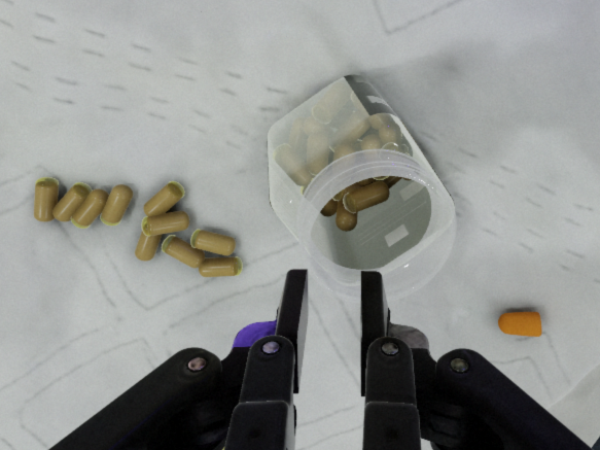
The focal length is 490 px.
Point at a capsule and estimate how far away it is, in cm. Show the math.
Position in the image: (79, 196)
Opposite edges: (58, 220), (84, 183)
Size in pixels = √((84 - 58)² + (220 - 183)²) = 45 px
Actual size ≈ 2.7 cm
Depth = focal length × actual size / size in pixels = 490 × 2.7 / 45 = 29.4 cm
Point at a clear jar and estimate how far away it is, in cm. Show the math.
Position in the image: (350, 126)
Opposite edges: (295, 238), (423, 154)
Size in pixels = √((423 - 295)² + (238 - 154)²) = 153 px
Actual size ≈ 6.5 cm
Depth = focal length × actual size / size in pixels = 490 × 6.5 / 153 = 20.8 cm
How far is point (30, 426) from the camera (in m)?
0.33
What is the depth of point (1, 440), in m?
0.33
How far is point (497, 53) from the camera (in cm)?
25.7
